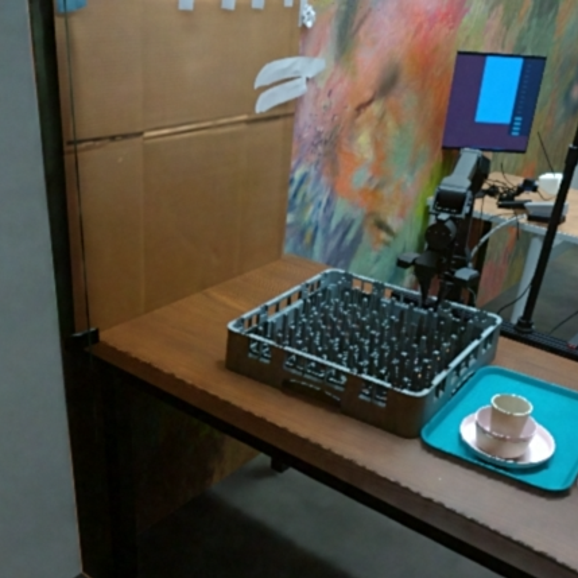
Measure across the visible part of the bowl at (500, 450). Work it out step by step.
Actual span ≈ 10.0 cm
Edge pixels: (475, 435), (526, 449)
Span in pixels = √((526 − 475)² + (449 − 435)²) = 53 px
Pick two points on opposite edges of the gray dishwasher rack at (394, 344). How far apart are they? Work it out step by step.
Actual span ≈ 52.8 cm
Edge pixels: (241, 316), (464, 381)
Span in pixels = √((464 − 241)² + (381 − 316)²) = 232 px
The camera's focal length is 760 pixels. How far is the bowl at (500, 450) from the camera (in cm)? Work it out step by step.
Depth = focal length × actual span / span in pixels = 760 × 10.0 / 53 = 143.4 cm
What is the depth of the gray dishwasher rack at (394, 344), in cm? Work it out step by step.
Depth = focal length × actual span / span in pixels = 760 × 52.8 / 232 = 173.0 cm
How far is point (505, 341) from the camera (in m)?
1.964
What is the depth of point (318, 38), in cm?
217.4
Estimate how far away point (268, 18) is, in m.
1.949
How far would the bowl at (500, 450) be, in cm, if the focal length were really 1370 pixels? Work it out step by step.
Depth = focal length × actual span / span in pixels = 1370 × 10.0 / 53 = 258.5 cm
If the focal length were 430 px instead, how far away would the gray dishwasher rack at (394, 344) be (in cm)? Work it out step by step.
Depth = focal length × actual span / span in pixels = 430 × 52.8 / 232 = 97.9 cm
